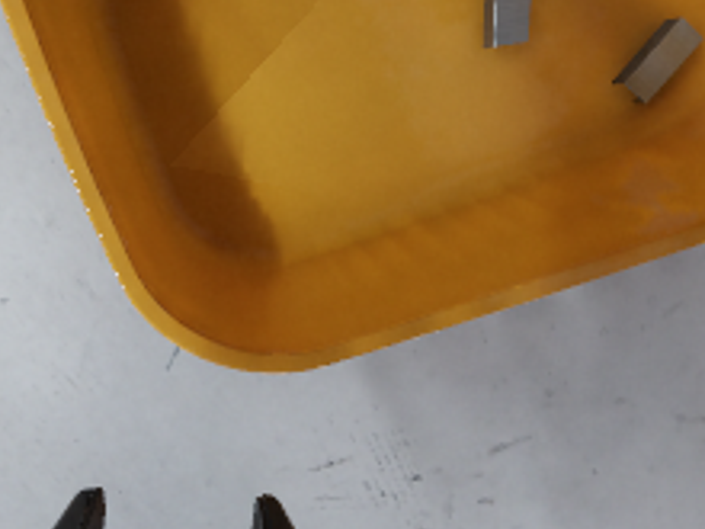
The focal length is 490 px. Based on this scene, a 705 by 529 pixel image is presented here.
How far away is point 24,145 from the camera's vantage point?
5.92 inches

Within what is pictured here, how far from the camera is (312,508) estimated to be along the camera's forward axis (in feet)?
0.817

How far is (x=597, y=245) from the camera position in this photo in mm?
176

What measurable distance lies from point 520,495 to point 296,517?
0.113 meters

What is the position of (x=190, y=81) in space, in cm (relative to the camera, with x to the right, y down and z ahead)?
(-6.2, -6.7, 16.6)

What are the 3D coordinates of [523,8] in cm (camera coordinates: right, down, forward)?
(4.8, -8.8, 19.9)

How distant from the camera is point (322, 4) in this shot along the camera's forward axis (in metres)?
0.177

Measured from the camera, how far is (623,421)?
11.56 inches

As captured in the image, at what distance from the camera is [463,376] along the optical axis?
25.4 centimetres

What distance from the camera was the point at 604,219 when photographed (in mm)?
192

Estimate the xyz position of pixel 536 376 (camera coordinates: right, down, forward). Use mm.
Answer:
(69, 51, 268)

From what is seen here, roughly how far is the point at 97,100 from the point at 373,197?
11.2 cm

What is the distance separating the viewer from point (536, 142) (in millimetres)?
225

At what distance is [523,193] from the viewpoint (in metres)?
0.214
